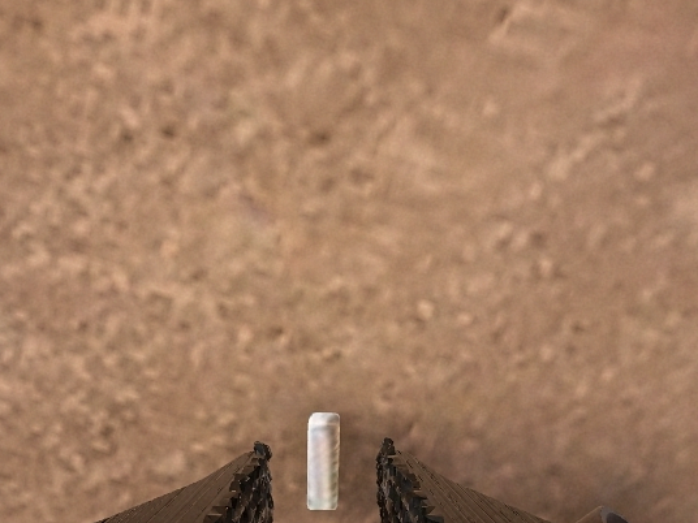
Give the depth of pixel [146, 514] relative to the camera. 8.5 cm
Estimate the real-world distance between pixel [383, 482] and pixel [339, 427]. 1.7 cm
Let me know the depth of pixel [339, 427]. 14.5 cm
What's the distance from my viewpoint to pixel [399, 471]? 11.2 cm
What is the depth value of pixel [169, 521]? 8.2 cm
